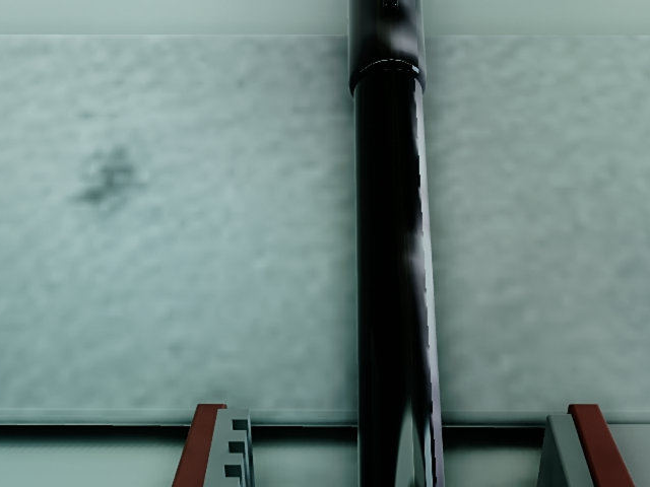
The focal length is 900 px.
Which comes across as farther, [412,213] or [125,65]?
[125,65]

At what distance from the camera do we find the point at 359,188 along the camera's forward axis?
13.3 cm

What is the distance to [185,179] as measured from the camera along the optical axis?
0.477 ft

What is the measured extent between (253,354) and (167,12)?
0.08 m

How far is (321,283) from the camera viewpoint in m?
0.14

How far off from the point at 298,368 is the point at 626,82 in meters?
0.08

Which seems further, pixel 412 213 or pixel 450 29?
pixel 450 29

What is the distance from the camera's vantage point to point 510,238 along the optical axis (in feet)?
0.45

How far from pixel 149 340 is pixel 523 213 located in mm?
60

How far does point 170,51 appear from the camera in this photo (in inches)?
6.26

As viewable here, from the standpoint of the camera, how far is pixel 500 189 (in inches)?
5.61

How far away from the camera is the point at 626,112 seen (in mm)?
149

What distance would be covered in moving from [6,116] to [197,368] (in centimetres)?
5.8

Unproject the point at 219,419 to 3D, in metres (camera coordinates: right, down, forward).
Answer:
(-0.013, 0.022, 0.114)

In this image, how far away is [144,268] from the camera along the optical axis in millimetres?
138

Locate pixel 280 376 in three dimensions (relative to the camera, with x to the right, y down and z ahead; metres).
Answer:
(-0.006, 0.019, 0.128)

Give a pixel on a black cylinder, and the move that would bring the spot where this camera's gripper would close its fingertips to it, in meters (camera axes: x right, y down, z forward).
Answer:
(397, 333), offset (0.000, -0.018, -0.002)

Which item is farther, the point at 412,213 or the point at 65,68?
the point at 65,68
